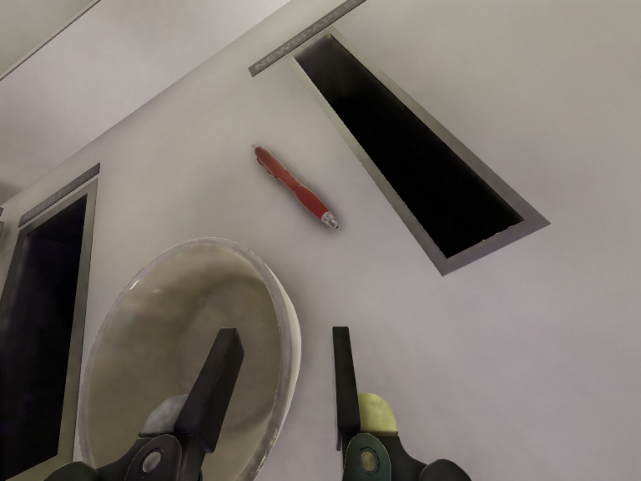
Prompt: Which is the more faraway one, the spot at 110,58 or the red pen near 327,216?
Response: spot at 110,58

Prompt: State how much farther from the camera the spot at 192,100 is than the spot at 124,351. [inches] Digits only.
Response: 6.9

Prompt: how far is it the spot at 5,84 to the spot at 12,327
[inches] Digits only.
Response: 12.7

